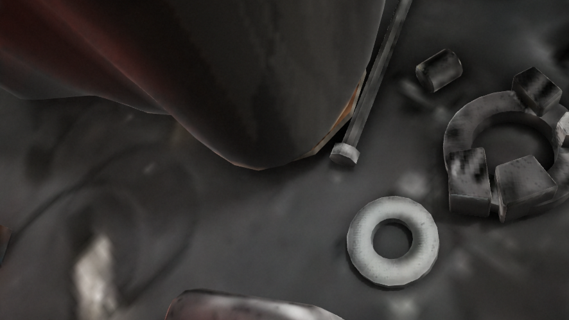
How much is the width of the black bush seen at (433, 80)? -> approx. 1.1 cm
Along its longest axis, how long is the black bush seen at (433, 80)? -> approx. 1.6 cm
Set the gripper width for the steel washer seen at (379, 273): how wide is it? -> approx. 2.7 cm
